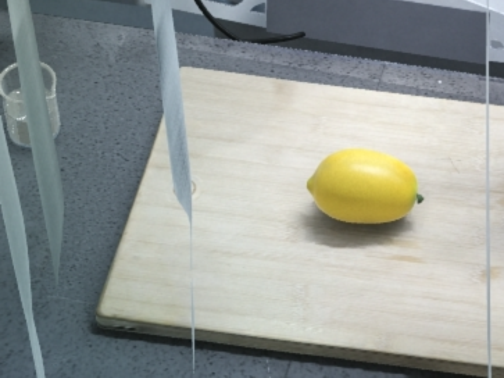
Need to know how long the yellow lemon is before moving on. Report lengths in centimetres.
9 centimeters.
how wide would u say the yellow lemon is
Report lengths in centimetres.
6 centimeters
